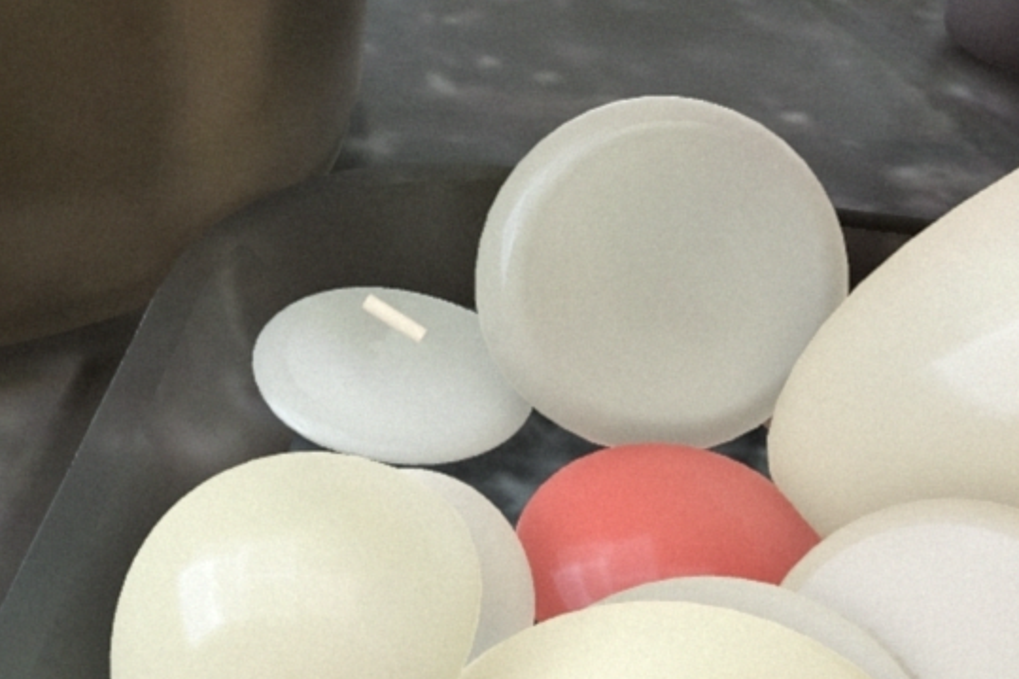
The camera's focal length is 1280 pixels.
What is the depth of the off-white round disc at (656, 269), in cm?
14.2
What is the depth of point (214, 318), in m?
0.154
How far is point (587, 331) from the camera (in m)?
0.144
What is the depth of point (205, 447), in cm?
14.1
